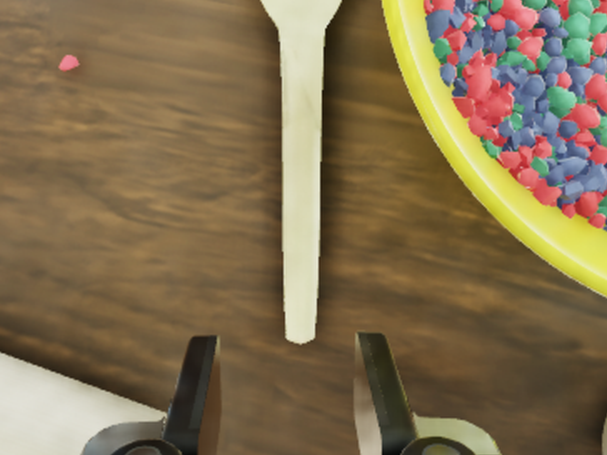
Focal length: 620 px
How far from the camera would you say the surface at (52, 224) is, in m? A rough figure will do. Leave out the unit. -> 0.20
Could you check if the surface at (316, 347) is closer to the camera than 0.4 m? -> Yes
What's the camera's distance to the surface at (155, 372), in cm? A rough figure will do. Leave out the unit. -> 20
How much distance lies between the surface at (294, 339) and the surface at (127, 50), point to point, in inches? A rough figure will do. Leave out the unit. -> 4
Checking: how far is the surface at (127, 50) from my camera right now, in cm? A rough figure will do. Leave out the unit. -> 19
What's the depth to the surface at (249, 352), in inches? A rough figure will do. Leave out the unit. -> 8
